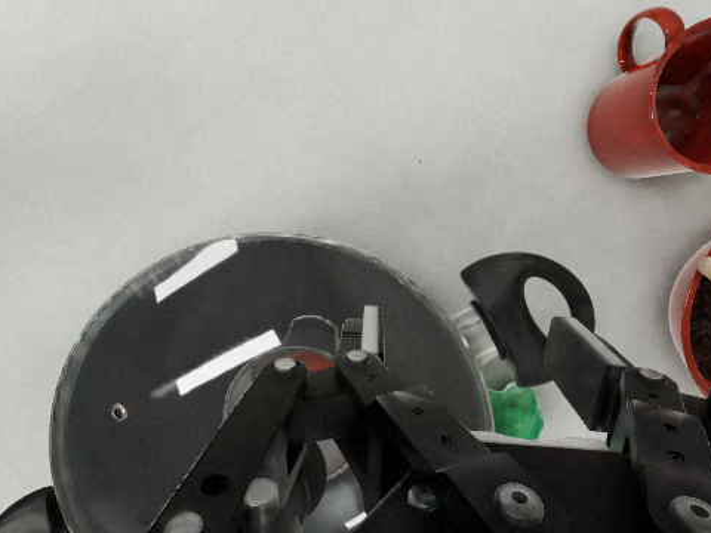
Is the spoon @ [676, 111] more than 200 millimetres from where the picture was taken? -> yes
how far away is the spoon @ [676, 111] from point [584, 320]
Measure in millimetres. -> Just about 186 millimetres.
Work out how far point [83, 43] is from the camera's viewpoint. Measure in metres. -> Point [83, 43] sits about 0.325 metres away.
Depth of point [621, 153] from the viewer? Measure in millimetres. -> That's 305 millimetres.
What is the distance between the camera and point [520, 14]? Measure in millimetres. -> The camera is 327 millimetres from point [520, 14].
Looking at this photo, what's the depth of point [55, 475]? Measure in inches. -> 9.5 inches from the camera.
